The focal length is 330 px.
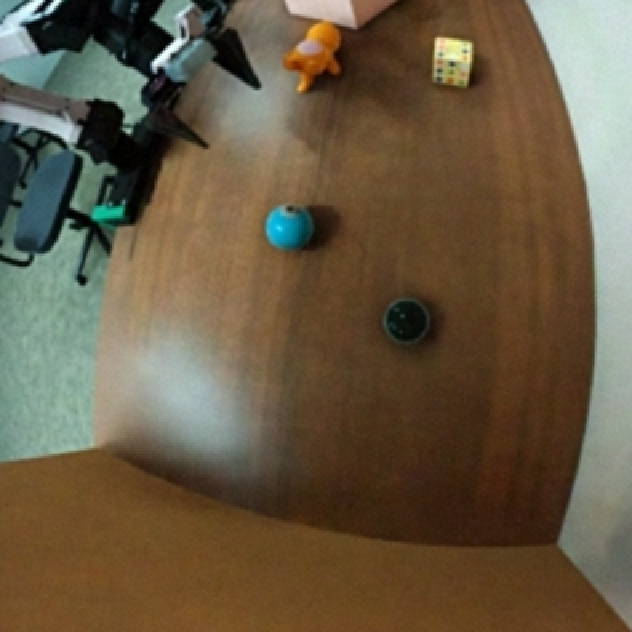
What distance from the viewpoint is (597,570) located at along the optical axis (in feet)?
0.64

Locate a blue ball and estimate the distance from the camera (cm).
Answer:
[298,223], 38.8 cm

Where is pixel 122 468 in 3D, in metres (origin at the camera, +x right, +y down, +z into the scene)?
(-0.326, 0.252, 0.454)

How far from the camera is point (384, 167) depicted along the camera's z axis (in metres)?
0.42

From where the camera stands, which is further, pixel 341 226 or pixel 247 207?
pixel 247 207

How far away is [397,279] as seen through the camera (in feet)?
1.32

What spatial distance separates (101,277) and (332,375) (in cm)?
162.7

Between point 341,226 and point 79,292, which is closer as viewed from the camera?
point 341,226

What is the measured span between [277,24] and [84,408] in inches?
74.07

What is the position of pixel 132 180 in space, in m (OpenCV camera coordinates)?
(-0.336, -0.242, 0.507)

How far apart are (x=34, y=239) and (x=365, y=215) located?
1.44 metres

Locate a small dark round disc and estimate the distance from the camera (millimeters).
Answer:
[413,317], 364 millimeters

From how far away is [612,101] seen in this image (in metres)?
0.23

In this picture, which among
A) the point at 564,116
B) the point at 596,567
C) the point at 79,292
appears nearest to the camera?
the point at 596,567

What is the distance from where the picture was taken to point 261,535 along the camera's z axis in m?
0.35

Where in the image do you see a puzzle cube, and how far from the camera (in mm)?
[453,69], 377 mm

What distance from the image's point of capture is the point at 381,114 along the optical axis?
0.43 m

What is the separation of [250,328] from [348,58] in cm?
48.9

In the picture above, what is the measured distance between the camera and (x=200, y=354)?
1.509 ft

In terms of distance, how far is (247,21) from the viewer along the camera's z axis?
545 millimetres
